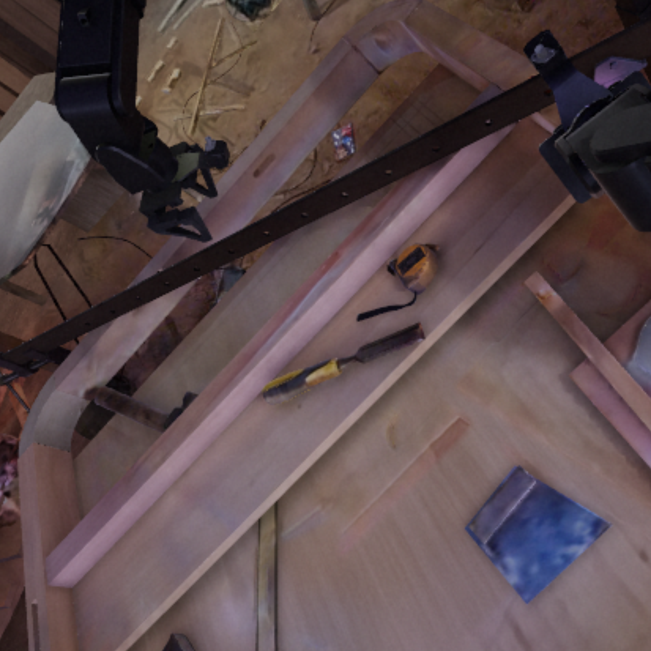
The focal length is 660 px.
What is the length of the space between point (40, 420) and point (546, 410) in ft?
3.29

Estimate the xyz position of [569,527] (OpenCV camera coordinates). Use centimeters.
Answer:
(24.2, 20.0, 63.2)

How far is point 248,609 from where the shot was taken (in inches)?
34.44

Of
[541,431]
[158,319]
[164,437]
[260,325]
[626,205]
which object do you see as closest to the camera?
[626,205]

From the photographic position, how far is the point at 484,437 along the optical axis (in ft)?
2.42

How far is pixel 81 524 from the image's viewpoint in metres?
1.08

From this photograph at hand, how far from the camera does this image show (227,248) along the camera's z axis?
1.05 meters

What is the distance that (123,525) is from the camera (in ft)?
3.45

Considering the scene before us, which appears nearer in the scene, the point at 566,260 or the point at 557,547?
the point at 557,547

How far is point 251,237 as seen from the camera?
1023 millimetres

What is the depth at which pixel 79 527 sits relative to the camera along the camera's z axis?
1077 mm

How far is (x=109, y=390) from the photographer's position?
1.29 meters

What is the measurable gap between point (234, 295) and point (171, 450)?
308mm

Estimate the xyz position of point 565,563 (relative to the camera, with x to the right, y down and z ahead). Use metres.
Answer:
(0.234, 0.232, 0.622)

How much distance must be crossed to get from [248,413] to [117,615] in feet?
1.15

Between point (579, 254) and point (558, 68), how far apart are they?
26.6 cm

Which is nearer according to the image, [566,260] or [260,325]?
[566,260]

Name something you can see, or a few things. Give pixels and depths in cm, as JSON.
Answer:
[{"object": "thin wooden stick", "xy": [615, 371], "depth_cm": 63.3}, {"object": "yellowish strip", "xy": [267, 591], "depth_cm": 86.1}, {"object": "blue metallic scraper", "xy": [516, 528], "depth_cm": 66.7}, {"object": "long dark metal strip", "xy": [415, 156], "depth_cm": 85.1}]
